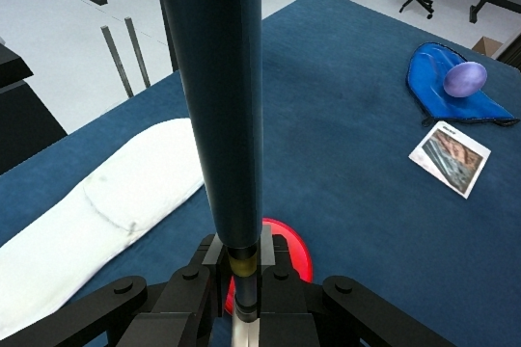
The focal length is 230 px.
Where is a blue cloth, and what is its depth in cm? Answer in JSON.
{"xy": [436, 56], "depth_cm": 54.2}
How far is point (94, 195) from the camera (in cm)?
22.7
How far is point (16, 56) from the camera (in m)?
0.303
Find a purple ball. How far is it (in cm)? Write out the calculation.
Position in the image: (454, 86)
Edge pixels: (457, 64), (472, 94)
Apparent span = sqrt((472 - 457)**2 + (94 - 64)**2) = 34 px
Physical span ~ 6.1 cm
Depth = focal length * physical span / apparent span = 230 * 6.1 / 34 = 41.3 cm
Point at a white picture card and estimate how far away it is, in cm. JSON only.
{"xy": [452, 168], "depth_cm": 34.4}
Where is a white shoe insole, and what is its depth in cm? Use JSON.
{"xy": [78, 222], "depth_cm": 21.7}
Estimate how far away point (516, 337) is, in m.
0.227
